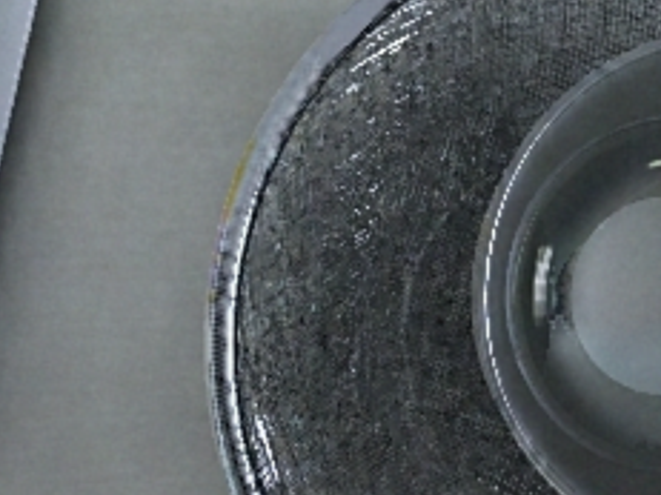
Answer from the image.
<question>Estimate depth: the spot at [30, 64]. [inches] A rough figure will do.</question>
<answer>Around 12 inches</answer>
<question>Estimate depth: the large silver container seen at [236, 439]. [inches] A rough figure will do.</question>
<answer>Around 9 inches</answer>
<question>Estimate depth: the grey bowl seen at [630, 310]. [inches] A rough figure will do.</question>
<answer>Around 11 inches</answer>
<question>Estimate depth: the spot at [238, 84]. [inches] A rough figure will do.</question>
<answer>Around 12 inches</answer>
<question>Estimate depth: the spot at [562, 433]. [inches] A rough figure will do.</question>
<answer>Around 11 inches</answer>
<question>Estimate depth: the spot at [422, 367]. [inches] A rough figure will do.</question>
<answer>Around 12 inches</answer>
